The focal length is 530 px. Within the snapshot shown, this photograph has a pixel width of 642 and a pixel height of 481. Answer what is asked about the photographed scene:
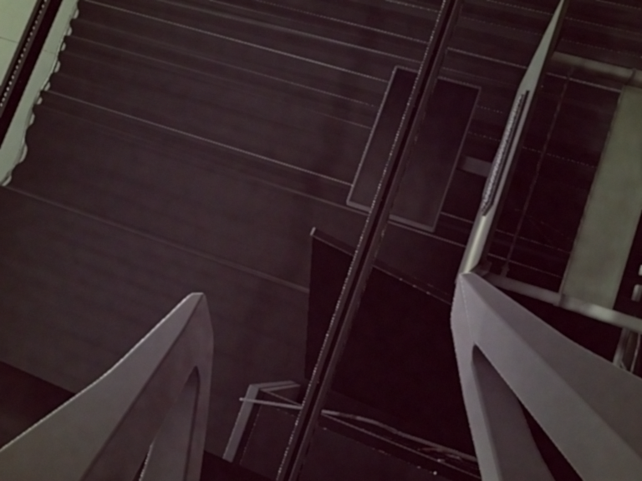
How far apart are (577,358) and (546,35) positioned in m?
1.79

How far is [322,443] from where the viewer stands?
1512 mm

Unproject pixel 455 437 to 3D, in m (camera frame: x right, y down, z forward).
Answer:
(0.480, 0.705, 1.904)

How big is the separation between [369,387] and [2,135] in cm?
130.5

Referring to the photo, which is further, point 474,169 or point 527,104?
point 474,169

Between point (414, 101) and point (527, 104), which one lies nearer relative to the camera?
point (414, 101)

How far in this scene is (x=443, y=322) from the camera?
4.958ft

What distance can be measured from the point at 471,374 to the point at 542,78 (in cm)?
150.8

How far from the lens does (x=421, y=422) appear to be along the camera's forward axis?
186.8 cm

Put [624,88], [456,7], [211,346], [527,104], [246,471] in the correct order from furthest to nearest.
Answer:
[624,88], [527,104], [456,7], [246,471], [211,346]

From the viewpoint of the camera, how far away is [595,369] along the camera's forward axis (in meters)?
0.07

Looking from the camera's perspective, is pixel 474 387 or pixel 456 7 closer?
pixel 474 387

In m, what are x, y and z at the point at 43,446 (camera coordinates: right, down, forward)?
(-0.032, 0.024, 0.062)

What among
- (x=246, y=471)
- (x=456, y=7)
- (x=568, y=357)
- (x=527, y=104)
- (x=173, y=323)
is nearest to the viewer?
(x=568, y=357)

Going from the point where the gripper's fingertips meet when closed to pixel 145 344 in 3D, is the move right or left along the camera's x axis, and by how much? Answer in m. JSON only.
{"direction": "left", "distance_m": 0.031}

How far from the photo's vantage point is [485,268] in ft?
4.86

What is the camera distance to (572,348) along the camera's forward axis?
0.07 m

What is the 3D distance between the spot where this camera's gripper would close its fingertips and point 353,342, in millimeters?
1546

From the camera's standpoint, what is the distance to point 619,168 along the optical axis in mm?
1684

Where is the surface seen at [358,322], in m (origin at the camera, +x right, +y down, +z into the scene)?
(0.109, 0.242, 1.562)

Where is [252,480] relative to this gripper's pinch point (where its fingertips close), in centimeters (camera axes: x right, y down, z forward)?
(-14.7, 49.2, 100.5)

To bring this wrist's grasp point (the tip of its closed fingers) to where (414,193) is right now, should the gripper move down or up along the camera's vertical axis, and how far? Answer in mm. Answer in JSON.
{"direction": "up", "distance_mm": 177}

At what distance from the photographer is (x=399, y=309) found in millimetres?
1499

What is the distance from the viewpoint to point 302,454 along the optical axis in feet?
3.65

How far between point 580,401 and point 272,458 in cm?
159.2

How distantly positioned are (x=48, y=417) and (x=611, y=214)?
1.86 metres

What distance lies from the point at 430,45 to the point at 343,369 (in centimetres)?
102.1
